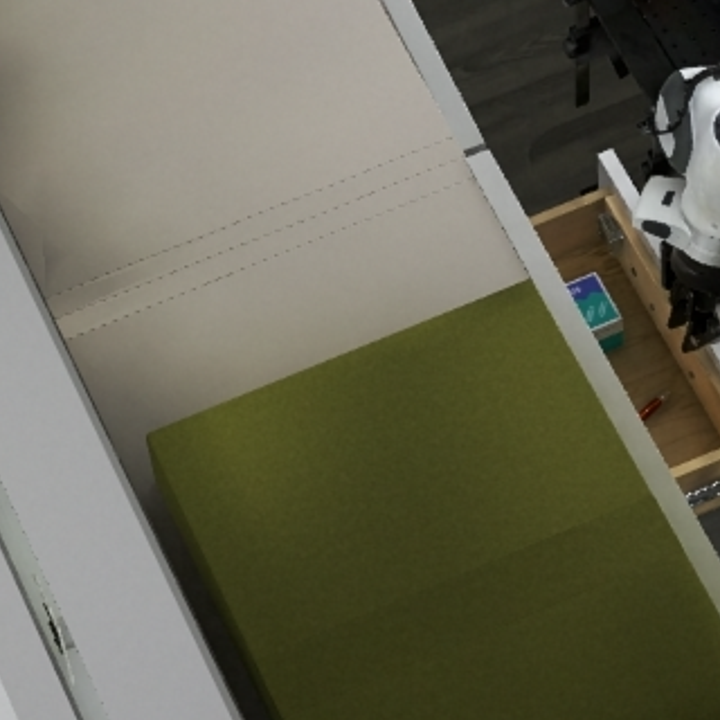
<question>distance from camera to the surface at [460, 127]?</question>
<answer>2.80 m</answer>
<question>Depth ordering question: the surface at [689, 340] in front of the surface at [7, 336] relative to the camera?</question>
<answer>no</answer>
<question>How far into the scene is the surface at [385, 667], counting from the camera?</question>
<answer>2.51 m</answer>
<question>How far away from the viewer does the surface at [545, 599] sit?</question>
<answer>2.52 m</answer>
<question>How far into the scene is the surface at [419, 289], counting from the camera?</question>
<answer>2.73 m</answer>
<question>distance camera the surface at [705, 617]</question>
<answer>2.51 m</answer>
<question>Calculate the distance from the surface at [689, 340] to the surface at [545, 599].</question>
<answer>1.82 m</answer>
